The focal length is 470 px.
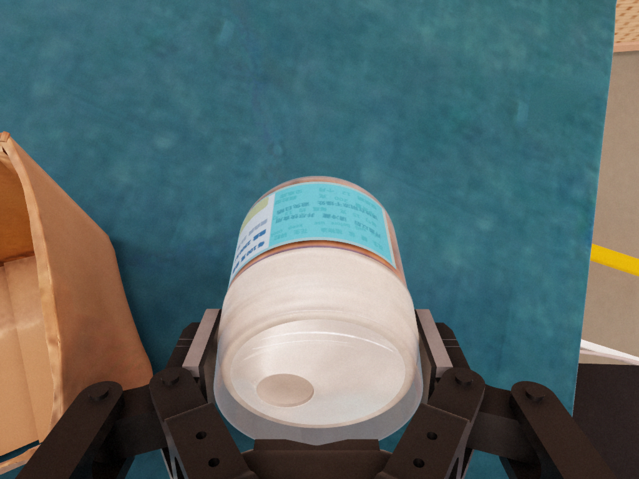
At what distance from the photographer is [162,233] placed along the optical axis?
1.061ft

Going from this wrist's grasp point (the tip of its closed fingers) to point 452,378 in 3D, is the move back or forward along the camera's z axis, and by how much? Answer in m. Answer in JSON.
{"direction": "back", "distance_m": 0.045}

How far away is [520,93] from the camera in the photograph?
0.39 m

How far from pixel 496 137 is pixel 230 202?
0.708 ft

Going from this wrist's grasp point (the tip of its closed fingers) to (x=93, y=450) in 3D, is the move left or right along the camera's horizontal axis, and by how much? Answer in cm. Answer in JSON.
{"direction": "left", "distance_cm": 5.5}

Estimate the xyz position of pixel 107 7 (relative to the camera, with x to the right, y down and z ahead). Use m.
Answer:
(-0.163, -0.178, 0.359)

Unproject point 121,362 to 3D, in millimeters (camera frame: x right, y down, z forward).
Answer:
(-101, 63, 239)

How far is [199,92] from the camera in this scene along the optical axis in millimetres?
351

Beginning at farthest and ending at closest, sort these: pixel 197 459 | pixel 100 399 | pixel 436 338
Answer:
pixel 436 338 → pixel 100 399 → pixel 197 459

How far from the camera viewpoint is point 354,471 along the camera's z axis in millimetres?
108

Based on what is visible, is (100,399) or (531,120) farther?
(531,120)

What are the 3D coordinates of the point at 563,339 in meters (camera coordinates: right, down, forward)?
(0.178, 0.073, 0.341)

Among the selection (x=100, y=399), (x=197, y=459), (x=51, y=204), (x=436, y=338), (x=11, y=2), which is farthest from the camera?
(x=11, y=2)

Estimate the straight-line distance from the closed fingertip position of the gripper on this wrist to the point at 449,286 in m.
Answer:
0.18

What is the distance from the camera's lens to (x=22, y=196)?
0.23 m

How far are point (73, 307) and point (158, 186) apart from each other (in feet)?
0.53

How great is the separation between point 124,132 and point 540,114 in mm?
326

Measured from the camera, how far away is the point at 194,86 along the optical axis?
35.2 cm

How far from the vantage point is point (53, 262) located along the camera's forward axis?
17.2 centimetres

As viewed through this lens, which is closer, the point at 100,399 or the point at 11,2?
the point at 100,399

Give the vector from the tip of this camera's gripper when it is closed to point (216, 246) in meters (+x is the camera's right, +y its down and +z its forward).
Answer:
(-0.071, -0.030, 0.144)

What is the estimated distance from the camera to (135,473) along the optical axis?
0.943ft

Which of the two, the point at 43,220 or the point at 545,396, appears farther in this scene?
the point at 43,220

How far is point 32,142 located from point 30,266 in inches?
3.57

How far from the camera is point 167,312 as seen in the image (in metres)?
0.31

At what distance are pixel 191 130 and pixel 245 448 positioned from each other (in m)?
0.22

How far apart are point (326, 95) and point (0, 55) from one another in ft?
0.78
